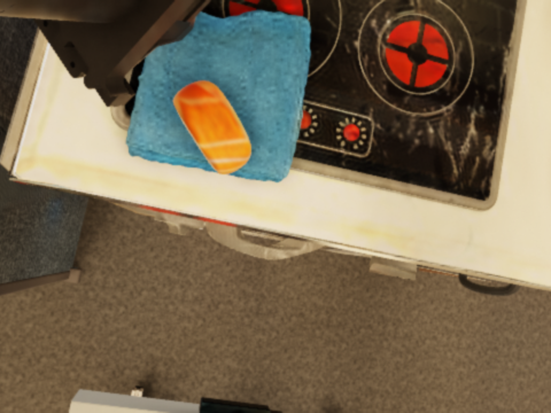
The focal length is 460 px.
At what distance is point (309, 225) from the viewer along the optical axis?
0.317 m

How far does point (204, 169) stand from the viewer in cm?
29.9

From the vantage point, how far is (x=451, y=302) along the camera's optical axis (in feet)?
3.507

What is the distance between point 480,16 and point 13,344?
3.129 feet

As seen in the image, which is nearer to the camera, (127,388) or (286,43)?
(286,43)

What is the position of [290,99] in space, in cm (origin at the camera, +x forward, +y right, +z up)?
(30.5, 1.0, 7.1)

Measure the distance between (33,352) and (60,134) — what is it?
30.35 inches

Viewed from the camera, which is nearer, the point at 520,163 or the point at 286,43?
the point at 286,43

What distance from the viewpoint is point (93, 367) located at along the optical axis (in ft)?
3.014

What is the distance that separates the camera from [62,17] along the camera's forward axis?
5.86 inches

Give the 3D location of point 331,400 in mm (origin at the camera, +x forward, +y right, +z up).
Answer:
(1003, 121, -424)

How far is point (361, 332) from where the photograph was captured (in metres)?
1.024

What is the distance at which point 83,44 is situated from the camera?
178 millimetres

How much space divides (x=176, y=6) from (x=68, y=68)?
6.2 centimetres

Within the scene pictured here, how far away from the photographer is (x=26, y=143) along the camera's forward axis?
11.29 inches

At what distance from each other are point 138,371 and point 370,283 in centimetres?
52.6

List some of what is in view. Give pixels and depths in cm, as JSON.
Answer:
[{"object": "salmon sushi", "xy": [209, 118], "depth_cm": 26.7}]

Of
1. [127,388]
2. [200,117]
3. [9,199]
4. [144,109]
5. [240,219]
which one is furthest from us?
[127,388]
